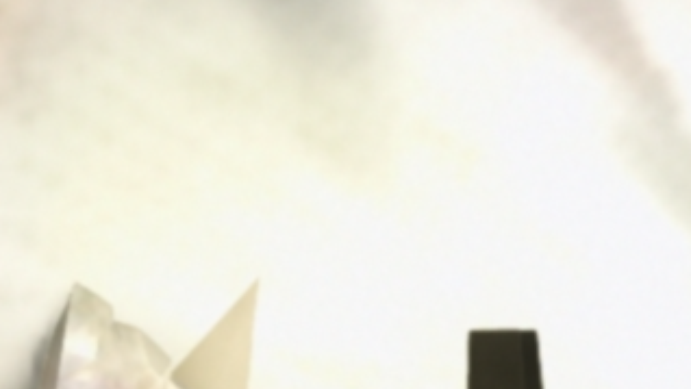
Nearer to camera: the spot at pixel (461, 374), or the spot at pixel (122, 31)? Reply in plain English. The closer one is the spot at pixel (122, 31).
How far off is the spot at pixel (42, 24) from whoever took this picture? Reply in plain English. Roughly 199 millimeters.
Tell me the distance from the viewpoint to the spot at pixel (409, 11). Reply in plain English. The spot at pixel (409, 11) sits about 201 millimeters away.
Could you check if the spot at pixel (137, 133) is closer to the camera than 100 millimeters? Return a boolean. false
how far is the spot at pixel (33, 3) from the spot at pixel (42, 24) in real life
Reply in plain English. Somewhere around 3 millimeters.
